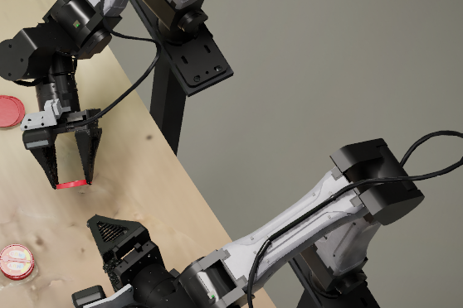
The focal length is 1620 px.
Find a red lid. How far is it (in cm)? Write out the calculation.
Pixel: (13, 254)
Edges: (0, 268), (30, 252)
Size in the image = sqrt((30 - 0)^2 + (268 - 252)^2) = 34 px
Actual size: about 4.9 cm
Depth = focal length * actual size / size in the image = 1620 * 4.9 / 34 = 233.5 cm
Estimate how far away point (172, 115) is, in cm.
276.9
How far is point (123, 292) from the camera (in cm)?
205.7
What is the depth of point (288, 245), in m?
1.950
